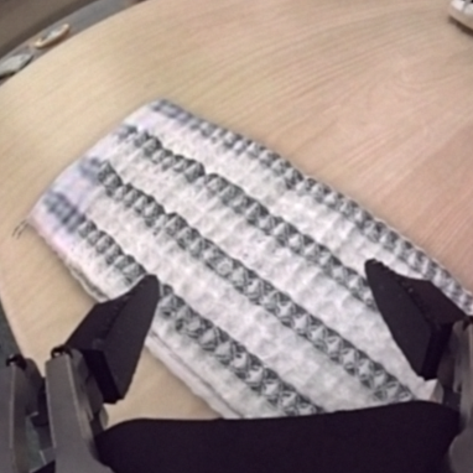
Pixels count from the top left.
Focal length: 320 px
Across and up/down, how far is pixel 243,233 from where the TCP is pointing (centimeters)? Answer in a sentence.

Move 0.8 centimetres left and 0.4 centimetres up to align with pixel 243,233.

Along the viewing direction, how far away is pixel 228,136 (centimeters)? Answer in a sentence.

The depth is 19.5 centimetres.

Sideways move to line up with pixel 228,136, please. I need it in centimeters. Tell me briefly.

Best guess: 1.8 centimetres left.

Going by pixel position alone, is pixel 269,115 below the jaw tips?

Nope.

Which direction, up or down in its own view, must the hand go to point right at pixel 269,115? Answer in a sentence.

Go up.

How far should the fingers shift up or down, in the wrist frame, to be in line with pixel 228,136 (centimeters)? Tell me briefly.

Estimate: 5.8 centimetres up.

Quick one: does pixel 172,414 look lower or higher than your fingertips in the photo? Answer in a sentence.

Pixel 172,414 is lower in the photo.

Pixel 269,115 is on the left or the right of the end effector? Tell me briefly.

Looks like right.

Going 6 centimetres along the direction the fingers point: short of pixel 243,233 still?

Nope.

